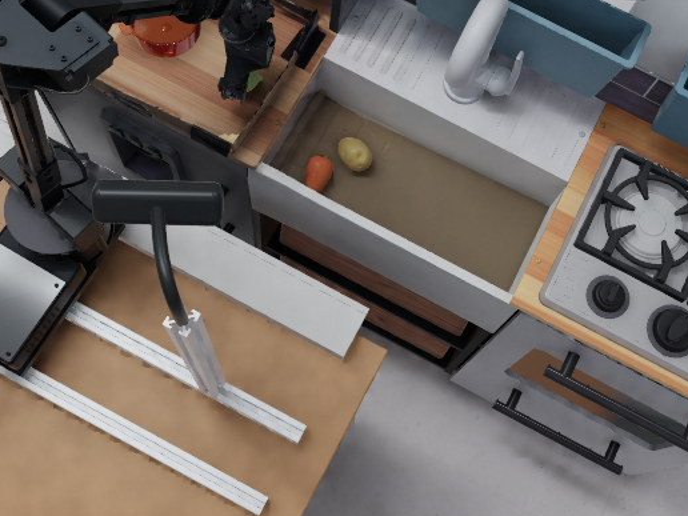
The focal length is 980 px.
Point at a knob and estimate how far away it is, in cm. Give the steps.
Location: (675, 338)
Edges: (667, 350), (681, 309)
Apparent size = sqrt((681 - 667)**2 + (350 - 309)**2) = 43 px
Real size ~ 4.8 cm
Depth = focal length * real size / apparent size = 980 * 4.8 / 43 = 109.4 cm
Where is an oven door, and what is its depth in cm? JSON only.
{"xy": [631, 432], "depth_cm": 134.6}
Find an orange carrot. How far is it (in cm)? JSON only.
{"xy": [318, 175], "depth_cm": 118.1}
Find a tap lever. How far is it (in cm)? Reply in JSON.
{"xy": [503, 76], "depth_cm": 109.6}
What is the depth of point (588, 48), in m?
0.991
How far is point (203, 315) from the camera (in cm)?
105.9
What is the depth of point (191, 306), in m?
1.061
